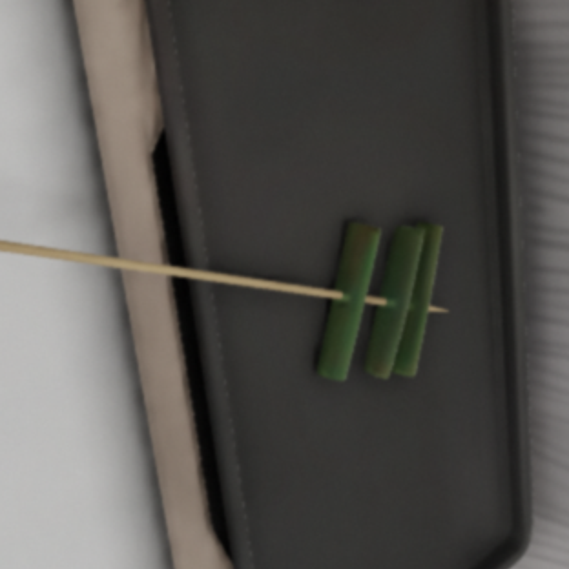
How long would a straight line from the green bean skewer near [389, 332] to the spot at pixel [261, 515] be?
The distance is about 8.8 cm.

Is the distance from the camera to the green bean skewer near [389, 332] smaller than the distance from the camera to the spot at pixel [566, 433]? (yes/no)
Yes.

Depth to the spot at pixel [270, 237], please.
Around 38.7 cm.

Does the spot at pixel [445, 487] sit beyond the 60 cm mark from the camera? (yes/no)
No.

